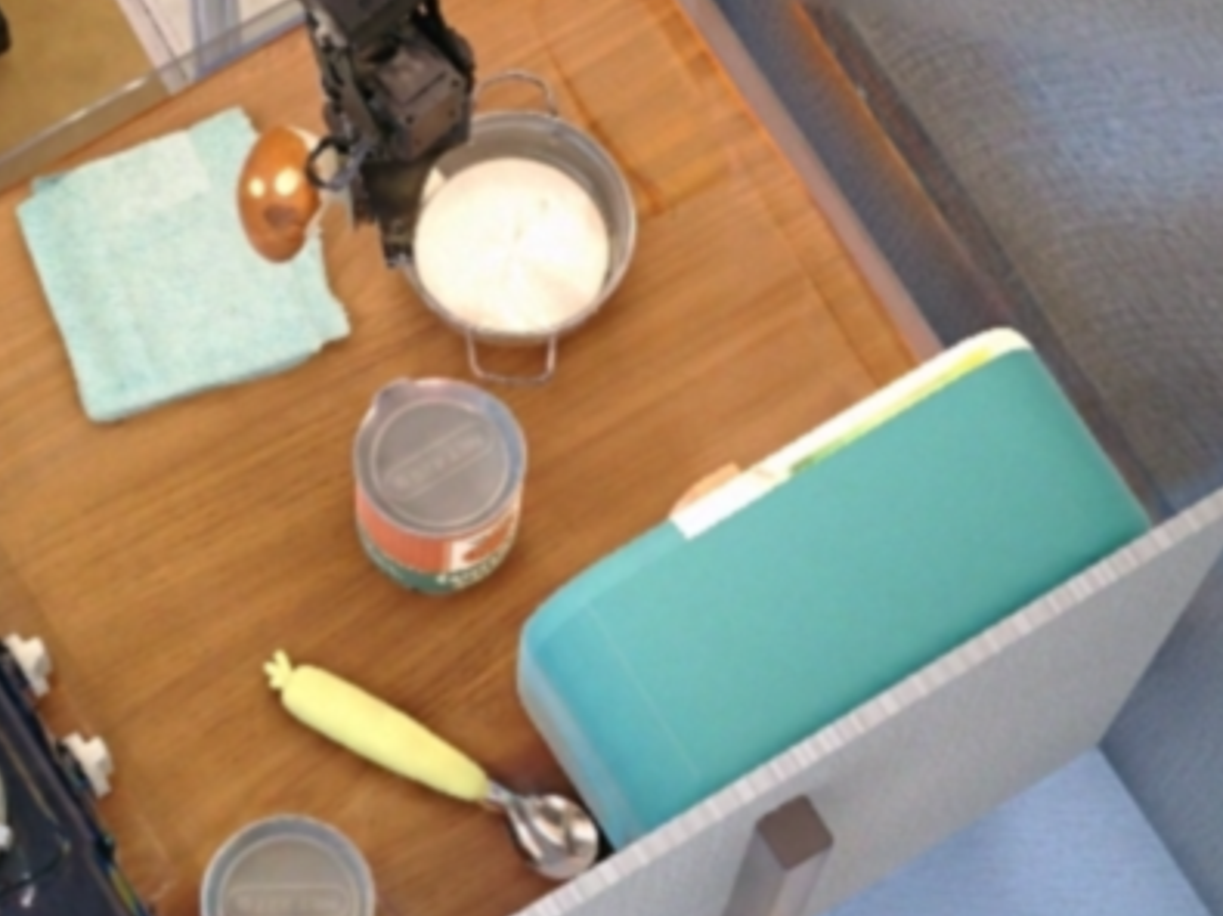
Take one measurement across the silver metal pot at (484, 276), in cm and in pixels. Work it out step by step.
Physical size ≈ 9.9 cm
Edge pixels: (467, 340), (578, 127)
Size in the image = √((578 - 467)² + (340 - 127)²) = 240 px
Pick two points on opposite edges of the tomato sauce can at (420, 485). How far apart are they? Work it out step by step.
Physical size ≈ 6.5 cm
Edge pixels: (356, 485), (523, 485)
Size in the image = 523 - 356 = 167 px
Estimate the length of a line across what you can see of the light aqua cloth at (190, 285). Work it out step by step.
Physical size ≈ 11.0 cm
Edge pixels: (141, 145), (225, 386)
Size in the image = √((225 - 141)² + (386 - 145)²) = 255 px
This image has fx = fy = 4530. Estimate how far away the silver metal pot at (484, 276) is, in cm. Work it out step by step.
Depth = focal length · physical size / size in the image = 4530 · 9.9 / 240 = 186.9 cm
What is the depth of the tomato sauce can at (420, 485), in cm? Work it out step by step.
Depth = focal length · physical size / size in the image = 4530 · 6.5 / 167 = 176.3 cm
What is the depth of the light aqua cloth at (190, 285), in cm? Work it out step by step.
Depth = focal length · physical size / size in the image = 4530 · 11.0 / 255 = 195.4 cm
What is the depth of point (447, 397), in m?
1.777
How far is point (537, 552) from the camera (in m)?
1.842
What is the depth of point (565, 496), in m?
1.849
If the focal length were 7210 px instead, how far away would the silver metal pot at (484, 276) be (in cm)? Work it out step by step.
Depth = focal length · physical size / size in the image = 7210 · 9.9 / 240 = 297.4 cm
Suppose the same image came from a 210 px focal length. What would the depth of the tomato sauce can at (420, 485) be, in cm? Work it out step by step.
Depth = focal length · physical size / size in the image = 210 · 6.5 / 167 = 8.2 cm
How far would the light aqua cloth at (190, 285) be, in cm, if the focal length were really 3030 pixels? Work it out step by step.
Depth = focal length · physical size / size in the image = 3030 · 11.0 / 255 = 130.7 cm
